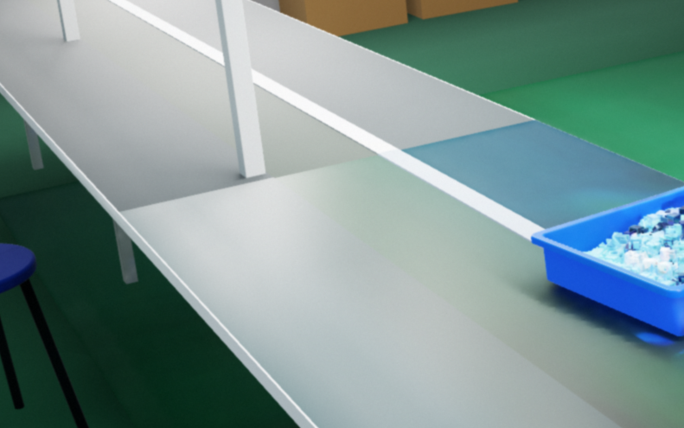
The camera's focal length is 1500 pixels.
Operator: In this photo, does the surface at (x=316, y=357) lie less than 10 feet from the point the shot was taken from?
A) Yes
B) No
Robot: A
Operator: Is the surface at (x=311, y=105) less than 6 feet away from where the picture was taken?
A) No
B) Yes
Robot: A
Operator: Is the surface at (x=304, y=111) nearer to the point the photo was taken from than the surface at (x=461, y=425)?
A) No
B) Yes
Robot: A
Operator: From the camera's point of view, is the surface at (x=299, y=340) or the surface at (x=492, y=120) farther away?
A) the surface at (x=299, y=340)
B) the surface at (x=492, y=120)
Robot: B
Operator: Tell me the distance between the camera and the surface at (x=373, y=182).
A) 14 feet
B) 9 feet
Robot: B
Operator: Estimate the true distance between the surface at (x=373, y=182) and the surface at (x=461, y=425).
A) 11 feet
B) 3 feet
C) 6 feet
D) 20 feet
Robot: B
